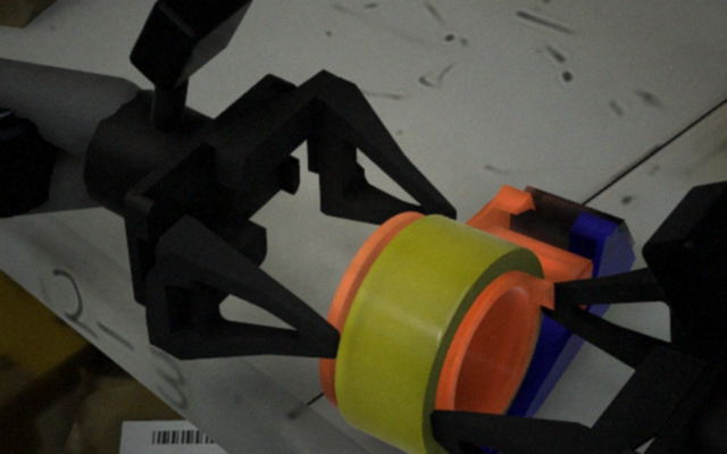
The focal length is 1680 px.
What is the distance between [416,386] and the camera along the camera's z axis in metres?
0.645

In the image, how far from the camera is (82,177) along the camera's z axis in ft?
2.443

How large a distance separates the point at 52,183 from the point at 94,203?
21 mm

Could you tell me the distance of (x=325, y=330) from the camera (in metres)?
0.657

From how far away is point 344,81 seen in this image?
28.72 inches

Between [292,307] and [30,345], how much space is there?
0.701 meters

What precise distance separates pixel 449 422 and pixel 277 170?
0.573ft

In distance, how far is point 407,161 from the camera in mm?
715

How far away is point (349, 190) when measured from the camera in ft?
2.468

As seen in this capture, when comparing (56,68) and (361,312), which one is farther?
(56,68)

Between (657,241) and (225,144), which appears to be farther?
(225,144)

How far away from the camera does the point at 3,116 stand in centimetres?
72.0

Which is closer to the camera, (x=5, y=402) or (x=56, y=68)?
(x=56, y=68)

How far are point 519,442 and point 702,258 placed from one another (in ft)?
0.334

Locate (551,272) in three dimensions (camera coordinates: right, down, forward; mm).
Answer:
(82, 20, 733)

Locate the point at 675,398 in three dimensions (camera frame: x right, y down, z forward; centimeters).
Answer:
(11.2, 6.2, 60.5)

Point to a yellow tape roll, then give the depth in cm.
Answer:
(382, 347), 65.1 cm

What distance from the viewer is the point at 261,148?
0.701m
